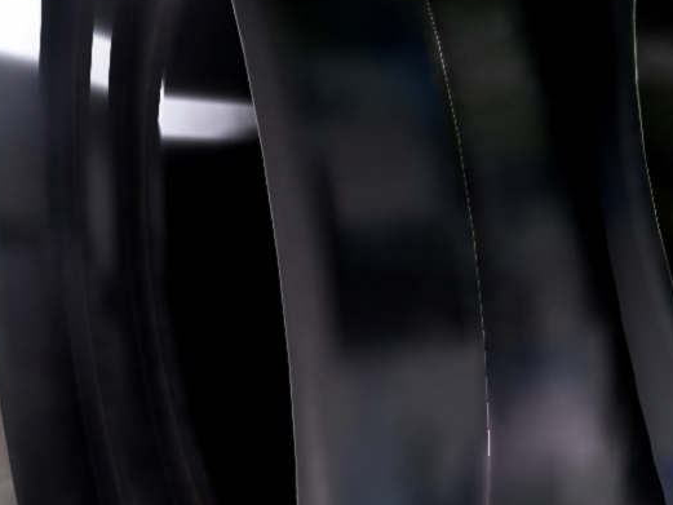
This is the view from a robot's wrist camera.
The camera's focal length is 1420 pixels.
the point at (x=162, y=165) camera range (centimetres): 15
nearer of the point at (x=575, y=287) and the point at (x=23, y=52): point at (x=575, y=287)
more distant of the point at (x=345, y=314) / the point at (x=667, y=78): point at (x=667, y=78)
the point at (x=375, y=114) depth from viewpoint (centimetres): 7
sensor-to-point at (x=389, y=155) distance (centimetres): 7
